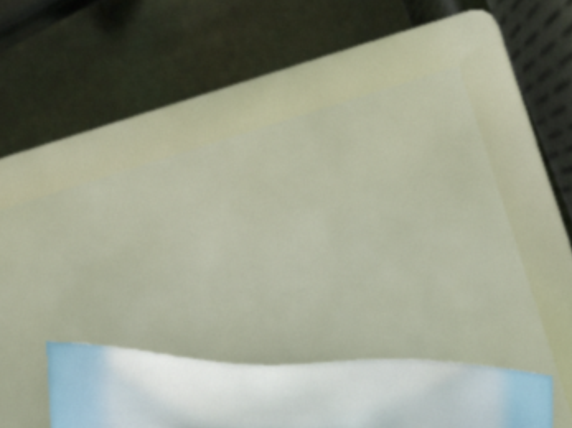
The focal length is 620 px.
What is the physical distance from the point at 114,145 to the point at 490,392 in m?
0.118

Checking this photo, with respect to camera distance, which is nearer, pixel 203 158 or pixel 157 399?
pixel 157 399

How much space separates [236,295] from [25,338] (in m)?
0.055

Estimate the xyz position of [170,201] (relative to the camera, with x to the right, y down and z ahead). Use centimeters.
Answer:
(-2.9, -0.3, 16.2)

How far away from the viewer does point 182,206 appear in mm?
161

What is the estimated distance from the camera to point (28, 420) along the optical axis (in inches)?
6.19

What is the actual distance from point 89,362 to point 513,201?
4.54 inches

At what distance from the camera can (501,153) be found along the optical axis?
15.7cm

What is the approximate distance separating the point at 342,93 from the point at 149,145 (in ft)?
0.168

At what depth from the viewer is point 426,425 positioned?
78 mm

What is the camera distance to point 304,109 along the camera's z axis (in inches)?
6.39

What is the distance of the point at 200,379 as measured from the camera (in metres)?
0.079

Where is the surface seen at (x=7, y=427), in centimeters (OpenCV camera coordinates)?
(-7.0, 5.4, 15.7)

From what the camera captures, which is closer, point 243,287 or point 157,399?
point 157,399

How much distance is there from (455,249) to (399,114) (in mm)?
37

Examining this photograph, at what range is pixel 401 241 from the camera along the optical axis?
156 millimetres

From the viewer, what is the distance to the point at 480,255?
0.507 feet

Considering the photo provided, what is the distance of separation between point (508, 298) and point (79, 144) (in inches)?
4.56

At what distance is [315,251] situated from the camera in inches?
6.20

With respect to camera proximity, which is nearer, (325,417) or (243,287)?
(325,417)

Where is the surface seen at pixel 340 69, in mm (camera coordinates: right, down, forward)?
(14, -37, 163)
